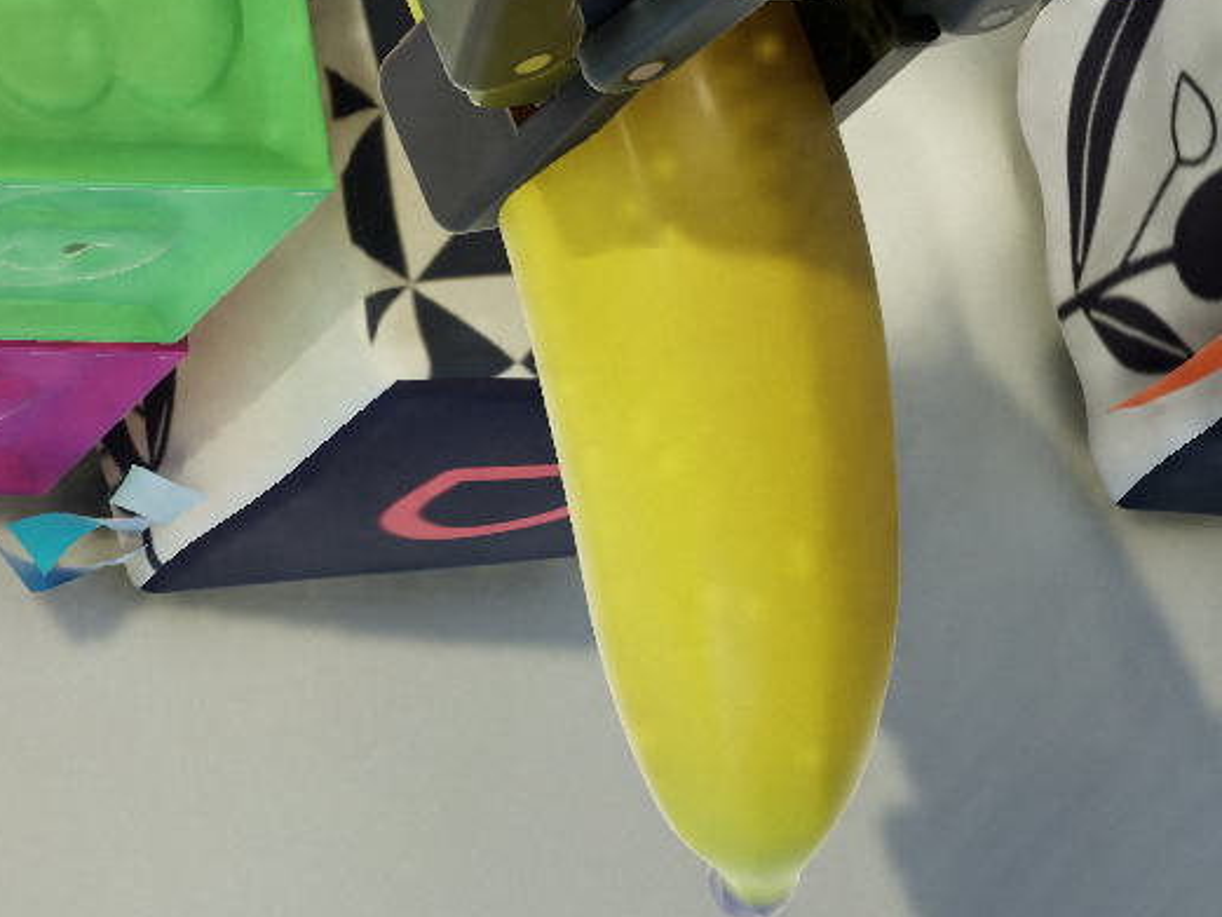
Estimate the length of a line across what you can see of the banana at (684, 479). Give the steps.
Physical span ≈ 3.7 cm
Edges: (567, 507), (895, 431)
Span in pixels = √((895 - 567)² + (507 - 431)²) = 337 px
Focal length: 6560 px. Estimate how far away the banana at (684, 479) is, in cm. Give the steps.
Distance = focal length × physical span / span in pixels = 6560 × 3.7 / 337 = 72.0 cm
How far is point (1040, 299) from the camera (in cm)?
99.8
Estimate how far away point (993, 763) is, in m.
0.965
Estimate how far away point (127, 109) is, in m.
0.820
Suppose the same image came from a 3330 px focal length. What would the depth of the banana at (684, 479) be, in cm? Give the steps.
Distance = focal length × physical span / span in pixels = 3330 × 3.7 / 337 = 36.6 cm
